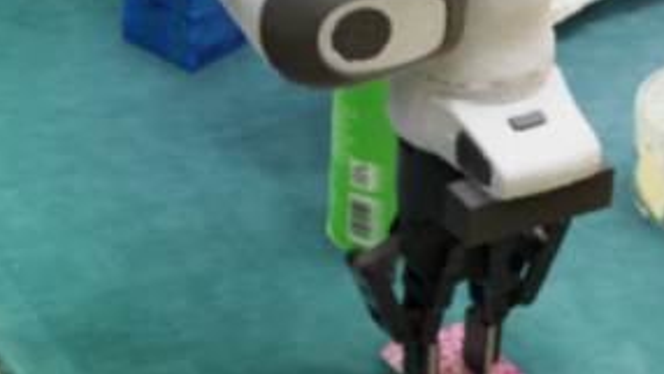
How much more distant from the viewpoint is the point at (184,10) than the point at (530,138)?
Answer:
Just about 0.4 metres.
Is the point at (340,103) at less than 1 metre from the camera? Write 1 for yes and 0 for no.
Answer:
0
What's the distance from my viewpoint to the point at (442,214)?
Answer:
Roughly 2.1 metres from the viewpoint.
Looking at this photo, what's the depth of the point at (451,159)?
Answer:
I'd estimate 2.1 metres.
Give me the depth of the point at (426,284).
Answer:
Around 2.2 metres.
